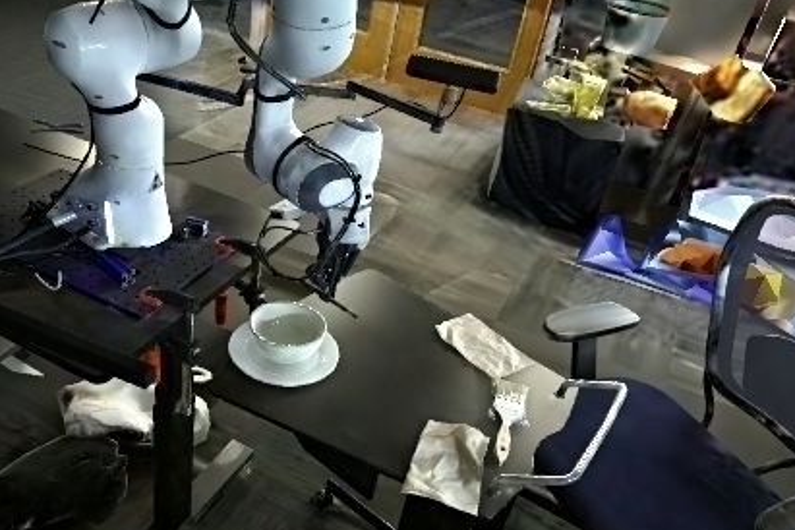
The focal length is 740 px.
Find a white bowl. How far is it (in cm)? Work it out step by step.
Position in the image: (291, 331)
Opposite edges: (250, 332), (326, 332)
Size in pixels = 326 - 250 = 76 px
Actual size ≈ 12.9 cm
Distance from the camera = focal length × actual size / size in pixels = 740 × 12.9 / 76 = 125.6 cm
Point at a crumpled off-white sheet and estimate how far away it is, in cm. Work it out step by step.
Position in the image: (432, 472)
Opposite edges: (414, 452), (483, 473)
Size in pixels = √((483 - 414)² + (473 - 452)²) = 72 px
Actual size ≈ 10.4 cm
Distance from the camera = focal length × actual size / size in pixels = 740 × 10.4 / 72 = 106.9 cm
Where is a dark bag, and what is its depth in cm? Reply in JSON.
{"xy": [66, 461], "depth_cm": 183.0}
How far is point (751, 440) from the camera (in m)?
2.33
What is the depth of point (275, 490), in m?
1.96
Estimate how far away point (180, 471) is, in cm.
162.1
